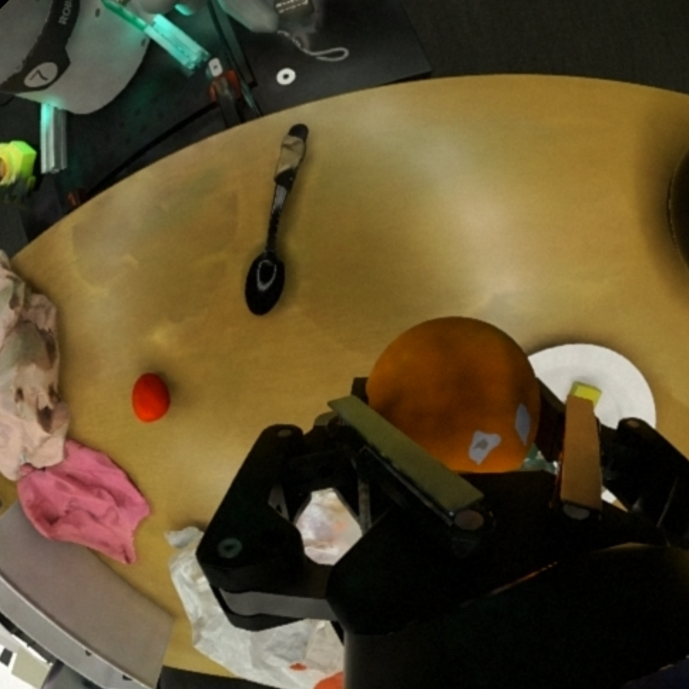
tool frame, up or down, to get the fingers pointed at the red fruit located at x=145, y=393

down

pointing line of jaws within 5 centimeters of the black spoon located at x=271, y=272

no

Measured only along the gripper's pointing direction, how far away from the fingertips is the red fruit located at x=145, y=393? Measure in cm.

~11.5 centimeters

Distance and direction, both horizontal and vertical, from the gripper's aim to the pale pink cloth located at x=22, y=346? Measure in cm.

37.8 centimeters to the left, 1.1 centimeters up

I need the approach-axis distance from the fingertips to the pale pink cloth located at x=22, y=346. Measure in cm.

~9.2 centimeters

